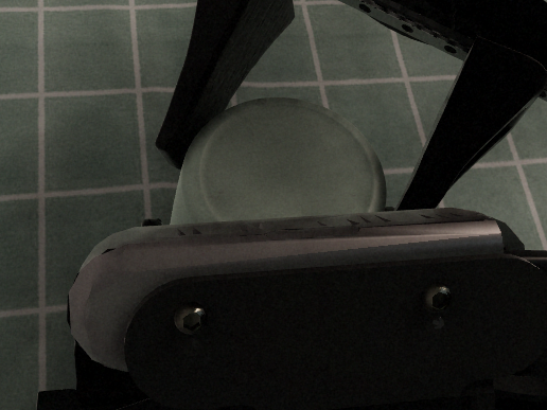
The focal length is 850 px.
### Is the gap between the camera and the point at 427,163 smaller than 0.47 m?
Yes

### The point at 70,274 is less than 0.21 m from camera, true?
No

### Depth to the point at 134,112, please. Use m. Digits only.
0.352

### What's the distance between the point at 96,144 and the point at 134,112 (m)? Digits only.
0.021

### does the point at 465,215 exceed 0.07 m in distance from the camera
Yes

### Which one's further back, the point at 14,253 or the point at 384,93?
point at 384,93

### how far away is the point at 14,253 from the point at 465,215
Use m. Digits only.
0.202

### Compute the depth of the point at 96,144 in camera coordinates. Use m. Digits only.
0.343

